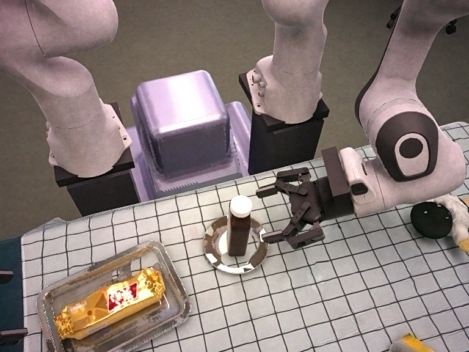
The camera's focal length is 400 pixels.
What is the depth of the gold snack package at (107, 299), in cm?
72.4
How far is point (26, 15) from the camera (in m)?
0.608
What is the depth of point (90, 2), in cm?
62.6
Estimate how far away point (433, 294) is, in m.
0.765
